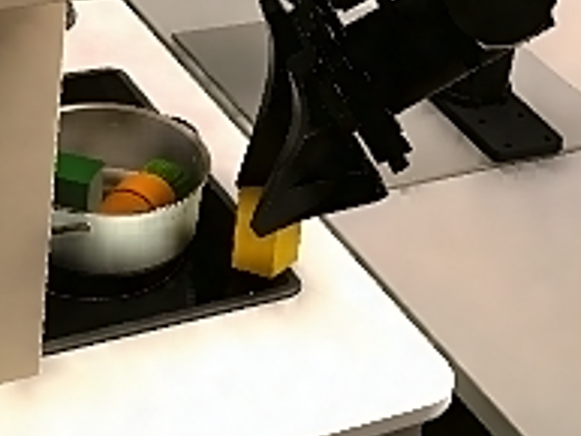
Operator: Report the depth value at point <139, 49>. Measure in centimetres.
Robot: The depth is 117.8 cm.
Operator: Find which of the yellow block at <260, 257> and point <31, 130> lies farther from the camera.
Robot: Farther: the yellow block at <260, 257>
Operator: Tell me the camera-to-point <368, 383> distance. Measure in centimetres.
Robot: 89.3 cm.
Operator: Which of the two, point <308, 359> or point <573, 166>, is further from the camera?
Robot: I'd go with point <573, 166>.
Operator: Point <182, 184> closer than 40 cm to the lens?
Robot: no
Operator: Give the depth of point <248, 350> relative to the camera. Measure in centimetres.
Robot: 90.6 cm or so.
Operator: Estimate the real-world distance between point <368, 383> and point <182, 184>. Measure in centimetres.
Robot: It comes to 17.7 cm.
